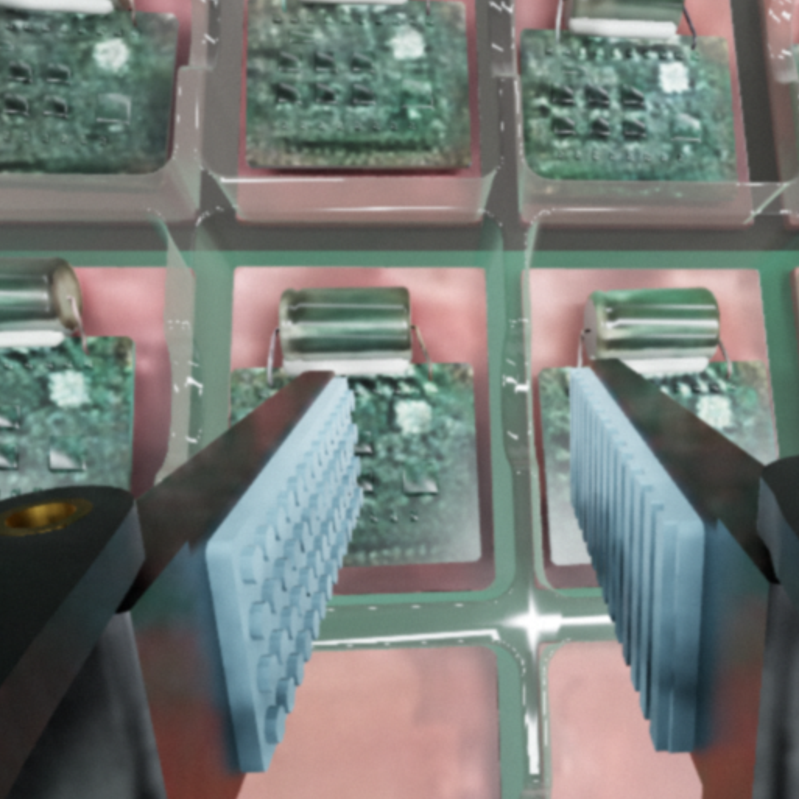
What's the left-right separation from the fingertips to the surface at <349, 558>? 24 mm to the left
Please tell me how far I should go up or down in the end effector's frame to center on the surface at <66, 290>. 18 mm up
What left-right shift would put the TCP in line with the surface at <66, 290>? 84 mm to the left
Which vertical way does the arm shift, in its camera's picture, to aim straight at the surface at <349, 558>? down
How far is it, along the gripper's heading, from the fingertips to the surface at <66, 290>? around 52 mm
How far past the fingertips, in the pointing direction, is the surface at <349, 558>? around 32 mm
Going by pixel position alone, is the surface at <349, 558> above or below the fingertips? below
